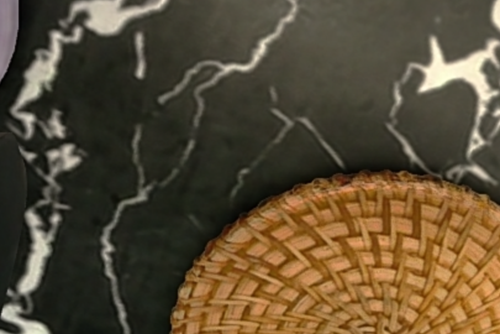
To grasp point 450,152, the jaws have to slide right.
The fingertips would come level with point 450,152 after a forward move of 1.8 inches.
